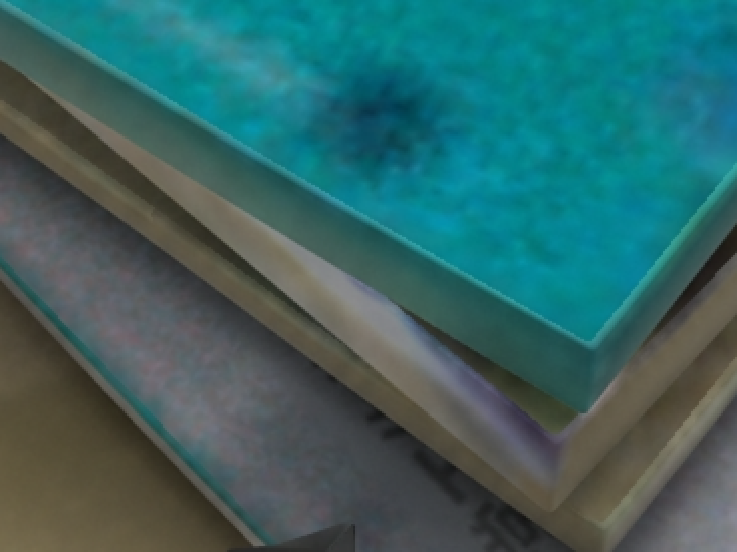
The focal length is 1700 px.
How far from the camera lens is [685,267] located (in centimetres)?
21.5

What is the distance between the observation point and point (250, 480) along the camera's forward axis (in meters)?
0.275

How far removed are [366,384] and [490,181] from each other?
0.064m

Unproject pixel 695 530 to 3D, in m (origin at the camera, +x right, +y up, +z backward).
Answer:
(0.051, -0.040, -0.263)

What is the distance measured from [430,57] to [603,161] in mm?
27

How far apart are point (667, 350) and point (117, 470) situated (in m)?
0.109

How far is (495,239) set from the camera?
206 millimetres

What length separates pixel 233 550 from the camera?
0.198m

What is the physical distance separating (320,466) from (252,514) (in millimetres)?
13

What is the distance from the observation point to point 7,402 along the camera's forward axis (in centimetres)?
30.3

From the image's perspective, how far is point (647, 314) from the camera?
0.695 feet

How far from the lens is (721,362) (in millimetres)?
252

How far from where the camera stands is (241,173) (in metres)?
0.222

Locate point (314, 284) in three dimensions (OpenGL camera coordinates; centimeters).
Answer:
(-0.8, -0.1, -24.4)

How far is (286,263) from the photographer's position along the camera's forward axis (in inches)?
9.74

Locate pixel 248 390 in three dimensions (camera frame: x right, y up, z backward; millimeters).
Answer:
(-20, -19, -282)
